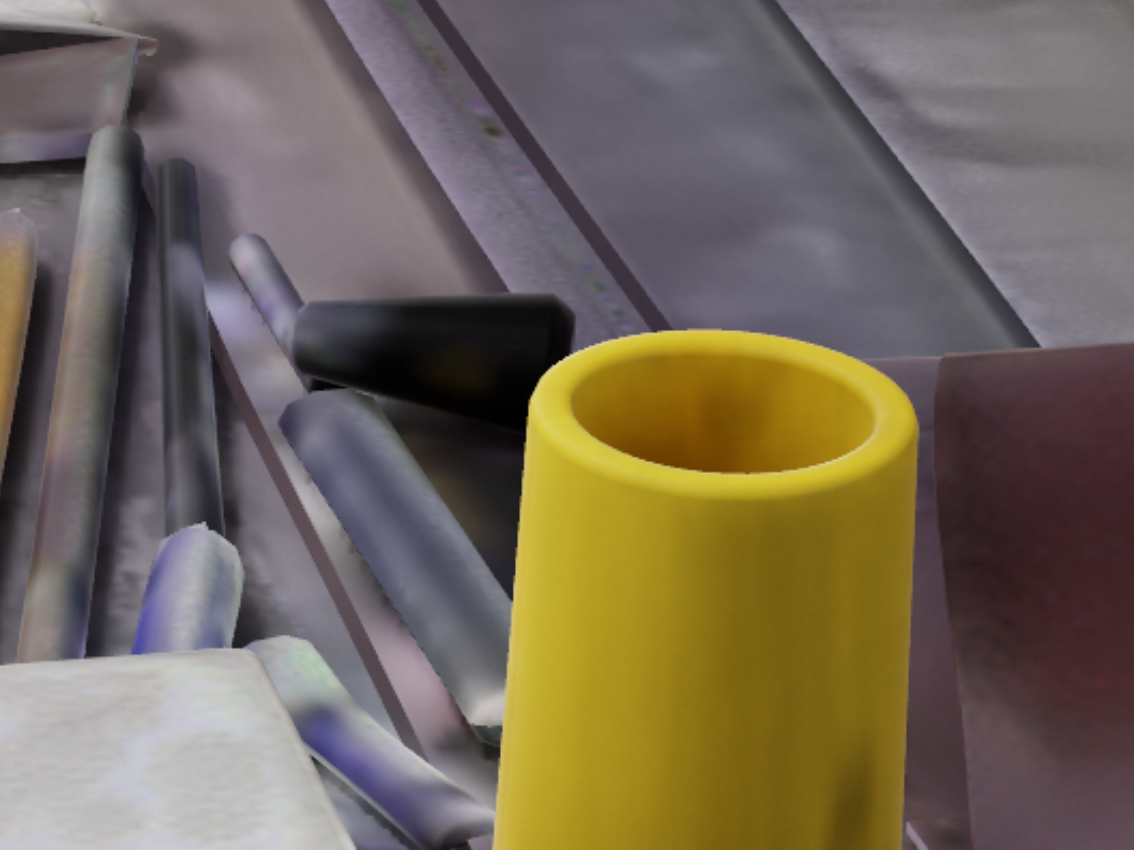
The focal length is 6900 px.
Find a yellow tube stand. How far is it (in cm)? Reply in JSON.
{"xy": [765, 587], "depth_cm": 46.1}
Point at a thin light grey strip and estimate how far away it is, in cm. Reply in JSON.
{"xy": [7, 28], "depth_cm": 82.1}
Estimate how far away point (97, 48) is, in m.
0.820
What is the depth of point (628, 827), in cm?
46.9
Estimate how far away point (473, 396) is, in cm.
72.8
